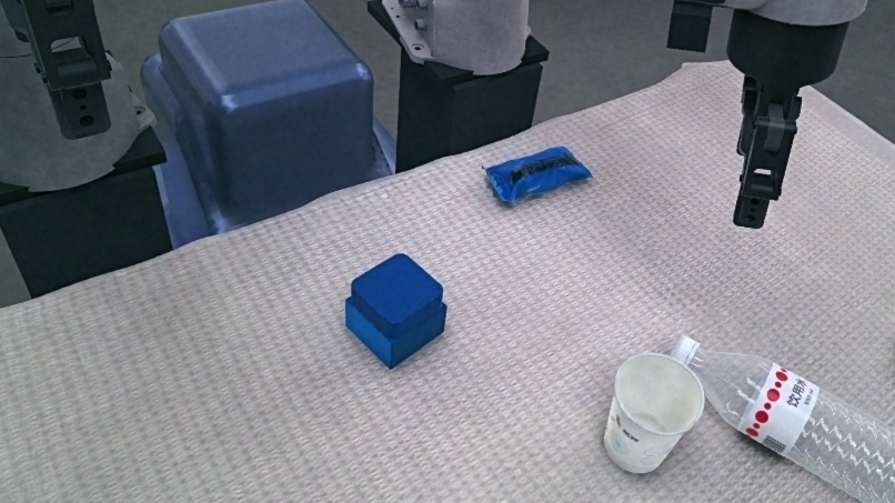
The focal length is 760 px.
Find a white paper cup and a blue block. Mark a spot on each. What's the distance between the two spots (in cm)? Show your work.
White paper cup: at (665, 404), depth ≈ 63.0 cm
Blue block: at (388, 308), depth ≈ 62.5 cm
Difference across the image ≈ 24.2 cm
Depth difference = 63.0 - 62.5 = 0.5 cm
Total distance = sqrt(difference across the image^2 + depth difference^2) = sqrt(24.2^2 + 0.5^2) = 24.2 cm
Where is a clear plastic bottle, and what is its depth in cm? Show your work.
Position in the image: (883, 481)
Edge pixels: (795, 462), (832, 395)
Size in pixels = sqrt((832 - 795)^2 + (462 - 395)^2) = 77 px
True size ≈ 6.2 cm
Depth = focal length * true size / size in pixels = 760 * 6.2 / 77 = 61.2 cm
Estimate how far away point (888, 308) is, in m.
0.80
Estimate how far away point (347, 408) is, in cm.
62.0
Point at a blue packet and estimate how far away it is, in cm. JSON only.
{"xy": [551, 175], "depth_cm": 83.3}
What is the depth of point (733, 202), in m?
0.89
